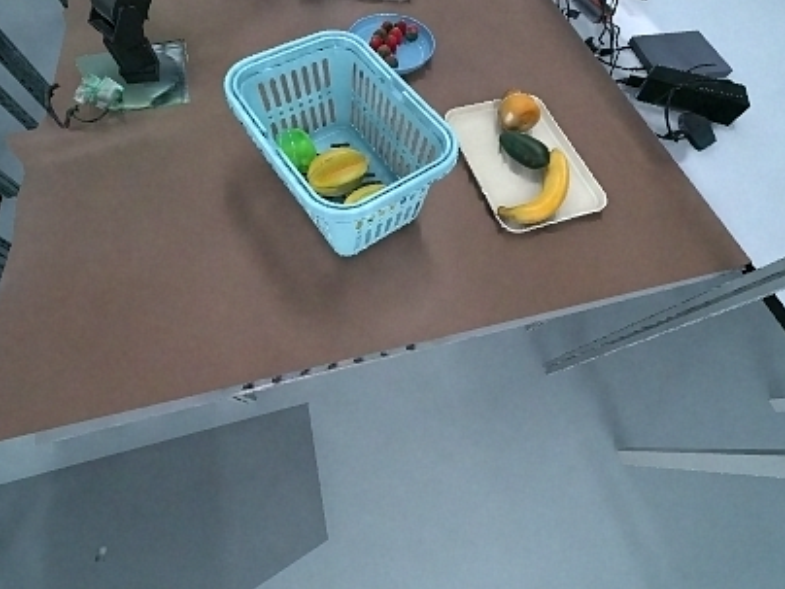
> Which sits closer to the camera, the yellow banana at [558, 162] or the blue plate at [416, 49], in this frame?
The yellow banana
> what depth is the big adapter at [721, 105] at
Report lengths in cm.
78.7cm
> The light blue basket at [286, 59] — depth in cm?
57.7cm
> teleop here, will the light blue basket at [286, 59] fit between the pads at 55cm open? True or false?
True
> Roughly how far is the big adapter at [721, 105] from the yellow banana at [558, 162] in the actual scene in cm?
43.0cm
